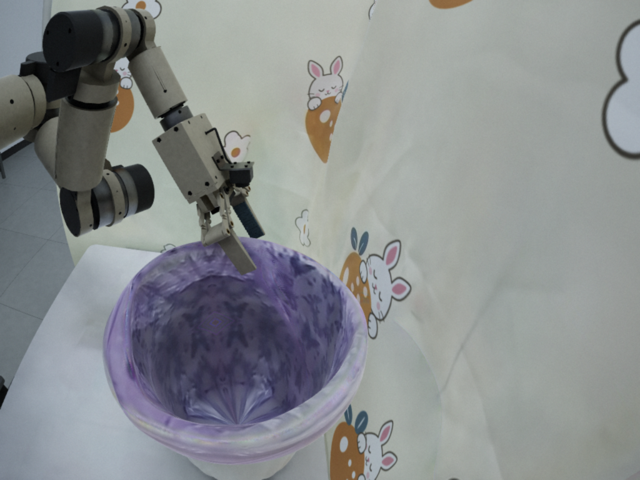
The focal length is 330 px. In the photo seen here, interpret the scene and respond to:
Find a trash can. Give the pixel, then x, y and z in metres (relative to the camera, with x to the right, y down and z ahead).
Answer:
(240,388), at (-0.140, 0.263, 0.532)

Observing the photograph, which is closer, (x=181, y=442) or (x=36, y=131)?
(x=181, y=442)

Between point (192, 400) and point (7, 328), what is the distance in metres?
1.517

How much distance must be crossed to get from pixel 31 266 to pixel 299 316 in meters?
2.009

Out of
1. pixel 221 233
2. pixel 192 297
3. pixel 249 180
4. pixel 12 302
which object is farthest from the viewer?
pixel 12 302

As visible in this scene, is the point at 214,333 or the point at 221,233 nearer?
the point at 221,233

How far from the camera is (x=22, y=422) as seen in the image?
338 millimetres

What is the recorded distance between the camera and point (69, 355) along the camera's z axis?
0.480 m

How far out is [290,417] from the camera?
226 mm

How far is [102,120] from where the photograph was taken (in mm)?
286

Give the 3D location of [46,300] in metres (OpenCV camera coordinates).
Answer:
(-1.464, 0.326, 1.314)

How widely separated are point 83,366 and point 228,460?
0.461m

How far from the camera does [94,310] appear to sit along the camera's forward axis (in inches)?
22.95

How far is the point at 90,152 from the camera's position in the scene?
0.991 feet

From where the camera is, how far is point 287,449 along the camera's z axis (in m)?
0.221

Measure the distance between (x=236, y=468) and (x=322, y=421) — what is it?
16.8 centimetres

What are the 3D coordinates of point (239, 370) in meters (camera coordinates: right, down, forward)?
(-0.140, 0.225, 0.527)

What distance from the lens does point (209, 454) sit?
0.201 meters
